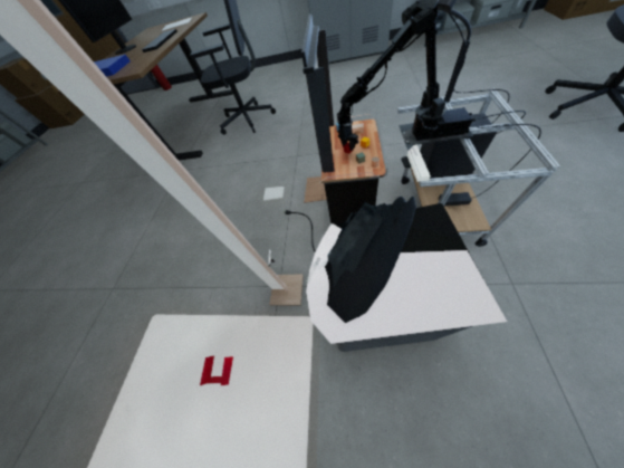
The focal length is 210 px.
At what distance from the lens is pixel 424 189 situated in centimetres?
119.1

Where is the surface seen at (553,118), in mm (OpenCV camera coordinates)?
(1816, -837, 1527)

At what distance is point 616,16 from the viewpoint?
124.4cm

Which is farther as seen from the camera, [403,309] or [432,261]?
[432,261]

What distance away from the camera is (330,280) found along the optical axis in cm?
65.3

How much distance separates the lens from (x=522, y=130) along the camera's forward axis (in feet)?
2.616

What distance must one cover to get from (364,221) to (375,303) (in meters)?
0.273

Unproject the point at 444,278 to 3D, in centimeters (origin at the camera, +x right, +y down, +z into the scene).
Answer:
(40.4, 13.8, 59.6)

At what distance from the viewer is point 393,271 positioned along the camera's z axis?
2.093 ft

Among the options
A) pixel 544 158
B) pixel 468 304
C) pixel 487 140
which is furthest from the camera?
pixel 487 140

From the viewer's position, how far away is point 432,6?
54.6cm

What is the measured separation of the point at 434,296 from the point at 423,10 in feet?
2.497

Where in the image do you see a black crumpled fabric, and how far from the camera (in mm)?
[368, 242], 669 mm

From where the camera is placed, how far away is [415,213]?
74.4cm

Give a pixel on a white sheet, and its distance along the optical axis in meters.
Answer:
(405, 307), 0.574 meters

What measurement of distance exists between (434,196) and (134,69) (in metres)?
2.262

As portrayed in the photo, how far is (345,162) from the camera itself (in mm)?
895

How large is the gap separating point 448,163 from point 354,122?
1.733 feet

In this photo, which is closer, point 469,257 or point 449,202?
point 469,257
